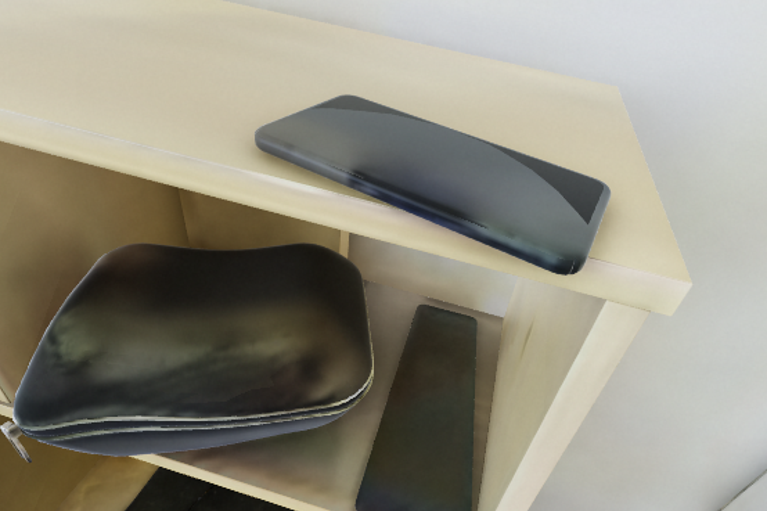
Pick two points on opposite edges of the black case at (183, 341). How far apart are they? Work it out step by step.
Physical span ≈ 15.3 cm
Edges: (177, 246), (190, 450)
Span in the image = √((190 - 177)² + (450 - 246)²) = 204 px
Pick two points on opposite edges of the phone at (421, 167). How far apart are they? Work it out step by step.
Physical span ≈ 14.0 cm
Edges: (287, 116), (596, 234)
Span in the image = √((596 - 287)² + (234 - 116)²) = 331 px
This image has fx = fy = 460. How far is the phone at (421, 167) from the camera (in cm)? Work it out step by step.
Distance = focal length × physical span / span in the image = 460 × 14.0 / 331 = 19.5 cm
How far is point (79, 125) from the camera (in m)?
0.19
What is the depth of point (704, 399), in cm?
58.2
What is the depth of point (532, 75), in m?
0.35
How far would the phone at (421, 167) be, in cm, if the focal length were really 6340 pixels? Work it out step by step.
Distance = focal length × physical span / span in the image = 6340 × 14.0 / 331 = 268.2 cm
